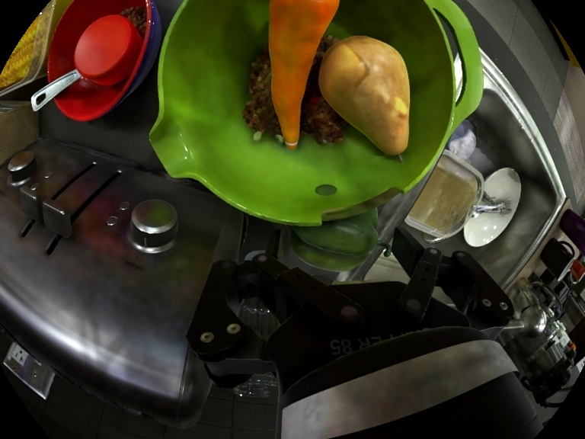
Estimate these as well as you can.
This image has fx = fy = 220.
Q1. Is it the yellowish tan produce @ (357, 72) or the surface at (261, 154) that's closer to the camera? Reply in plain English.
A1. Closer: the yellowish tan produce @ (357, 72)

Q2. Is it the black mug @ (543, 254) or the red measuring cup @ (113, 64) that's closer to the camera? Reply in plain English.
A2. Closer: the red measuring cup

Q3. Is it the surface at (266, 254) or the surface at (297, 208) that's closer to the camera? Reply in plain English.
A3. Closer: the surface at (266, 254)

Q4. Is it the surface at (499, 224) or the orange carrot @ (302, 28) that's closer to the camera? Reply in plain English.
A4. Closer: the orange carrot @ (302, 28)

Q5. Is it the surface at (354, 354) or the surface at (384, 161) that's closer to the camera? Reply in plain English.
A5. Closer: the surface at (354, 354)

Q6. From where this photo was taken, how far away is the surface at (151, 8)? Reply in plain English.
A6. I'd estimate 92 millimeters.

